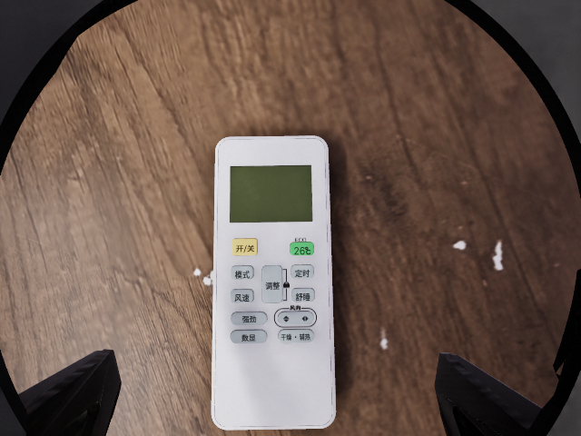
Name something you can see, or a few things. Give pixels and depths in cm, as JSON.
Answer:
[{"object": "white remote control", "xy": [289, 268], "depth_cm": 15.4}]

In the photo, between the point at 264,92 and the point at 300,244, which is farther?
the point at 264,92

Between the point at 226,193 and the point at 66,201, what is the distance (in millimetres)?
87

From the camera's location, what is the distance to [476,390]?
0.080 meters

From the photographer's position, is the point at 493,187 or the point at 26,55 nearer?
the point at 26,55

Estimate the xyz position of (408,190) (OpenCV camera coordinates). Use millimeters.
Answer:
(61, -14, 176)

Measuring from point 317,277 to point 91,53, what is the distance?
0.170 m

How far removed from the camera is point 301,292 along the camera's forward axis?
0.495 feet

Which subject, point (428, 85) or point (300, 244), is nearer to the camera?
point (300, 244)

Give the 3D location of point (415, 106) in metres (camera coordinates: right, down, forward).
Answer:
(0.066, -0.059, 0.182)

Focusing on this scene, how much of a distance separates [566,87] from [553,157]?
0.687 ft

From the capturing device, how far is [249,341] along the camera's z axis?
0.148m

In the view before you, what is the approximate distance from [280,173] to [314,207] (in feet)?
0.074

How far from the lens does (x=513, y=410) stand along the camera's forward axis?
6.9cm

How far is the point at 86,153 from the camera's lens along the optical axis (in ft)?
0.585

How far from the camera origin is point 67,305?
0.169 metres

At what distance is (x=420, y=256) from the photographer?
0.172 metres

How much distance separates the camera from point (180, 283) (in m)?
0.170
